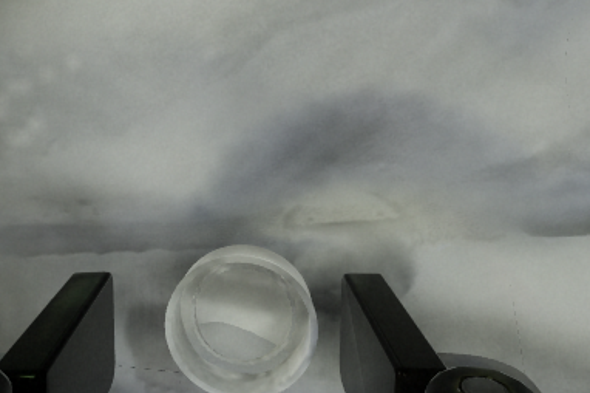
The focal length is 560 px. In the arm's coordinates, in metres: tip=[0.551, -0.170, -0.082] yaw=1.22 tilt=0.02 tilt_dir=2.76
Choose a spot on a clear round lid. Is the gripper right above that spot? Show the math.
Clear round lid: at (286, 304)
Spot straight below the gripper: (226, 302)
Gap right in the picture ≈ 0.012 m
Gap up in the picture ≈ 0.000 m
Picture right, in the arm's axes = (cos(yaw), sin(yaw)) = (cos(1.22), sin(1.22)) = (0.344, 0.939)
Picture up, in the arm's axes = (-sin(yaw), cos(yaw)) = (-0.939, 0.344)
Move = gap right × picture right + gap up × picture up = 0.012 × (0.344, 0.939) + 0.000 × (-0.939, 0.344) = (0.004, 0.011) m
Target = tip + move = (0.551, -0.170) + (0.004, 0.011) = (0.555, -0.159) m
Length of the move = √(0.004² + 0.011²) = 0.012 m
Lined up (within 0.02 m)? 0.012 < 0.02, so yes
